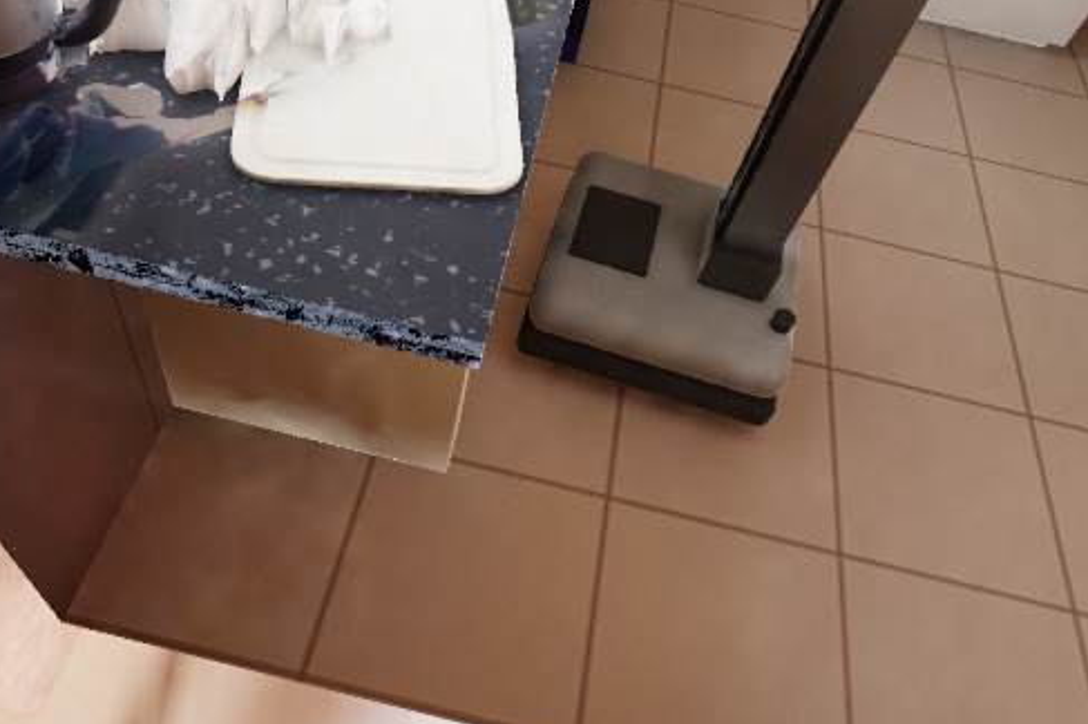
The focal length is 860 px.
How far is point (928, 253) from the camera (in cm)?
199.6
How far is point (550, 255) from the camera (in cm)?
158.5
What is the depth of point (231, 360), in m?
1.353
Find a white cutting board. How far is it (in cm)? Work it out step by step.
Pixel: (452, 61)
Edges: (246, 59), (515, 74)
Span in the image = √((515 − 246)² + (74 − 59)²) = 269 px
Real span ≈ 21.4 cm
Distance = focal length × real span ÷ span in the image = 860 × 21.4 ÷ 269 = 68.4 cm
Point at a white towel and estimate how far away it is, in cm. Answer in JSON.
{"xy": [204, 18], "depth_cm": 63.8}
